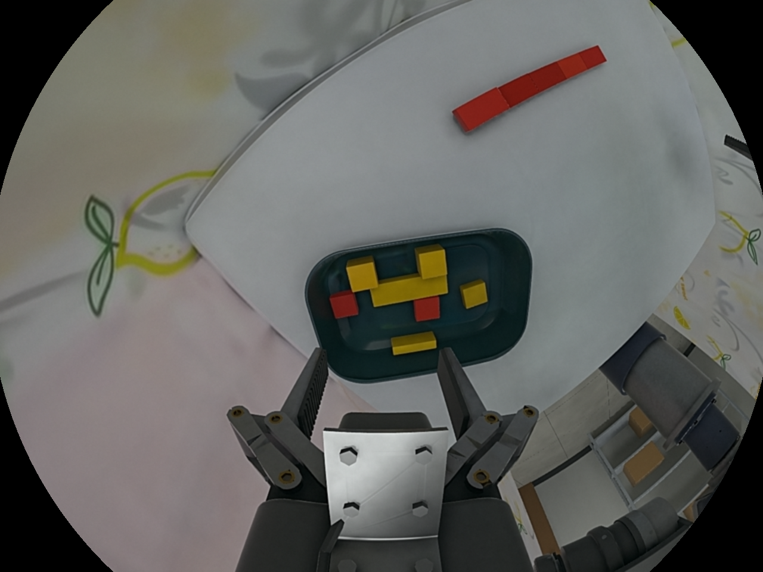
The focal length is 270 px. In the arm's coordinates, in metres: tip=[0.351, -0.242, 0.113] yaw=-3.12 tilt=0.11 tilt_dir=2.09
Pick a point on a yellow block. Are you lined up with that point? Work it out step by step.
Yellow block: pixel (408, 346)
Where the gripper would land: (376, 286)
Gap right in the picture ≈ 0.039 m
Gap up in the picture ≈ -0.084 m
Picture right, in the arm's axes = (cos(yaw), sin(yaw)) = (cos(-3.12), sin(-3.12)) = (-1.000, -0.022)
Picture up, in the arm's axes = (-sin(yaw), cos(yaw)) = (0.022, -1.000)
Move = gap right * picture right + gap up * picture up = 0.039 * (-1.000, -0.022) + (-0.084) * (0.022, -1.000) = (-0.041, 0.083) m
Target = tip + move = (0.351, -0.242) + (-0.041, 0.083) = (0.310, -0.159) m
Distance to move = sqrt((-0.041)^2 + 0.083^2) = 0.093 m
Lined up (within 0.02 m)? 0.093 >= 0.02, so no
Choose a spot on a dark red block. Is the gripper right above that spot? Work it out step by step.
Dark red block: pixel (546, 80)
Where the gripper would land: (376, 286)
Gap right in the picture ≈ 0.206 m
Gap up in the picture ≈ 0.258 m
Picture right, in the arm's axes = (cos(yaw), sin(yaw)) = (cos(-3.12), sin(-3.12)) = (-1.000, -0.022)
Picture up, in the arm's axes = (-sin(yaw), cos(yaw)) = (0.022, -1.000)
Move = gap right * picture right + gap up * picture up = 0.206 * (-1.000, -0.022) + 0.258 * (0.022, -1.000) = (-0.200, -0.263) m
Target = tip + move = (0.351, -0.242) + (-0.200, -0.263) = (0.151, -0.505) m
Distance to move = sqrt((-0.200)^2 + (-0.263)^2) = 0.330 m
Lined up (within 0.02 m)? 0.330 >= 0.02, so no
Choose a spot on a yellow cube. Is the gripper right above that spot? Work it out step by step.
Yellow cube: pixel (357, 268)
Where the gripper would land: (376, 286)
Gap right in the picture ≈ -0.020 m
Gap up in the picture ≈ 0.021 m
Picture right, in the arm's axes = (cos(yaw), sin(yaw)) = (cos(-3.12), sin(-3.12)) = (-1.000, -0.022)
Picture up, in the arm's axes = (-sin(yaw), cos(yaw)) = (0.022, -1.000)
Move = gap right * picture right + gap up * picture up = -0.020 * (-1.000, -0.022) + 0.021 * (0.022, -1.000) = (0.020, -0.021) m
Target = tip + move = (0.351, -0.242) + (0.020, -0.021) = (0.371, -0.263) m
Distance to move = sqrt(0.020^2 + (-0.021)^2) = 0.029 m
Lined up (within 0.02 m)? 0.029 >= 0.02, so no
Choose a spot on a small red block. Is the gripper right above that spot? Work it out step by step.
Small red block: pixel (341, 301)
Where the gripper would land: (376, 286)
Gap right in the picture ≈ -0.041 m
Gap up in the picture ≈ -0.023 m
Picture right, in the arm's axes = (cos(yaw), sin(yaw)) = (cos(-3.12), sin(-3.12)) = (-1.000, -0.022)
Picture up, in the arm's axes = (-sin(yaw), cos(yaw)) = (0.022, -1.000)
Move = gap right * picture right + gap up * picture up = -0.041 * (-1.000, -0.022) + (-0.023) * (0.022, -1.000) = (0.040, 0.024) m
Target = tip + move = (0.351, -0.242) + (0.040, 0.024) = (0.391, -0.218) m
Distance to move = sqrt(0.040^2 + 0.024^2) = 0.047 m
Lined up (within 0.02 m)? 0.047 >= 0.02, so no
